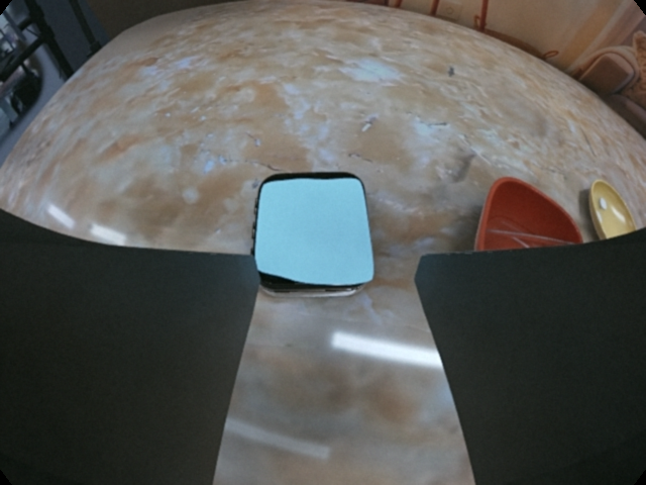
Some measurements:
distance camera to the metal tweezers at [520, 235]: 14.3 centimetres
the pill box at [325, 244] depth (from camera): 14.3 centimetres
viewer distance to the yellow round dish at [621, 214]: 17.4 centimetres
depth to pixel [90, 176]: 19.6 centimetres
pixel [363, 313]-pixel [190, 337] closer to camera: pixel [190, 337]
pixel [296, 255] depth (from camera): 14.1 centimetres
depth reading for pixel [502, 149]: 20.9 centimetres
